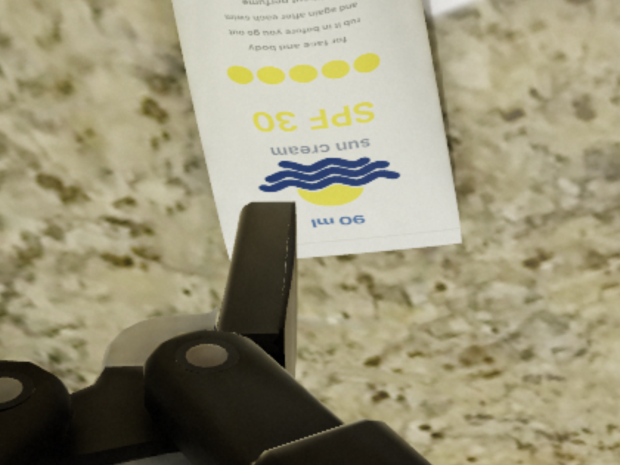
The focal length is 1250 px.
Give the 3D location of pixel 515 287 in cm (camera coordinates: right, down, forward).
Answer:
(5.3, 1.4, 32.1)

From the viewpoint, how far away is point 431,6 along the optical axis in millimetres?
263

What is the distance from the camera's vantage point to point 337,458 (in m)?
0.10

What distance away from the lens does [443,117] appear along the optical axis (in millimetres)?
284

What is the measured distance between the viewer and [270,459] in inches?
3.85

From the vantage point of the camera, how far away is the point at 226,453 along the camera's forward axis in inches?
4.16

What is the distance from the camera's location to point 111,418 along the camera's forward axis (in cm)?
12.0

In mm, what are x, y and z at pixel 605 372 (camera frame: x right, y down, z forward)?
(81, 38, 343)

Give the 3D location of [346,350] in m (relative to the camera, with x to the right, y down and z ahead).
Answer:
(0.010, 0.032, 0.341)

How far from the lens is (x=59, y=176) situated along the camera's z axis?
0.991ft

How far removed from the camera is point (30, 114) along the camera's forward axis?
0.949 ft

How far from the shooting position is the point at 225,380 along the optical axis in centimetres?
11.6
